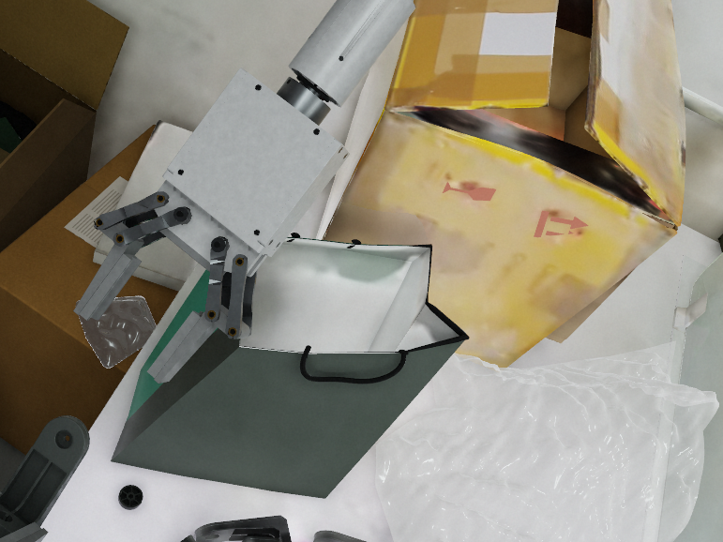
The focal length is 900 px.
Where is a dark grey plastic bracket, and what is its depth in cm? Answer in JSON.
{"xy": [48, 461], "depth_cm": 64.0}
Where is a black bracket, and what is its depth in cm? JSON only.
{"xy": [327, 541], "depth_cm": 86.7}
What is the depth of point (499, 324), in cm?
101.6
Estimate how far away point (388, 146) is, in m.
0.856
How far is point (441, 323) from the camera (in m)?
0.818
